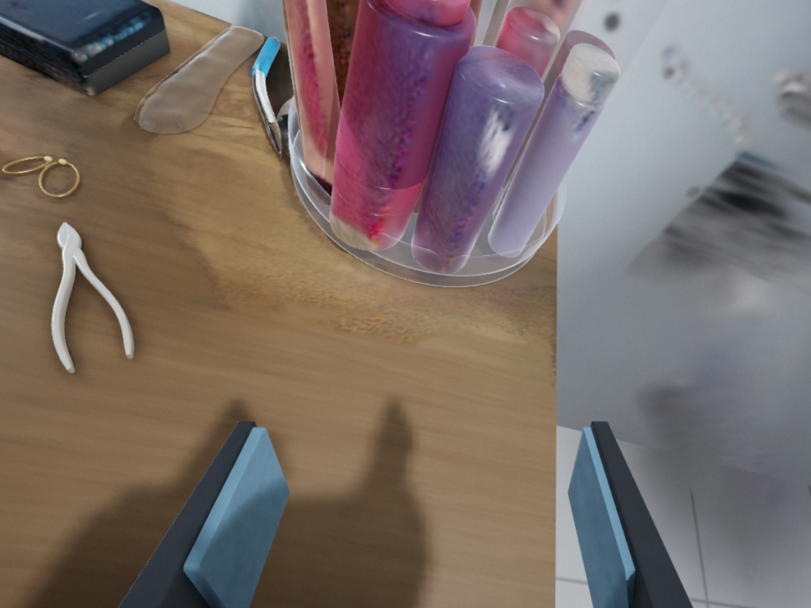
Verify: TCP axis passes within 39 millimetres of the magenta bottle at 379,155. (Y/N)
N

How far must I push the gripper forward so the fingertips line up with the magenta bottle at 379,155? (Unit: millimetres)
~176 millimetres

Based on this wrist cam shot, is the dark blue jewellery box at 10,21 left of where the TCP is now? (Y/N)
Y

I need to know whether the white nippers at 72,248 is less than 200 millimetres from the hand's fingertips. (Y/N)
N

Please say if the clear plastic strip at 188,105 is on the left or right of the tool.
left

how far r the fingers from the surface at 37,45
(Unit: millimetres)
~400 millimetres

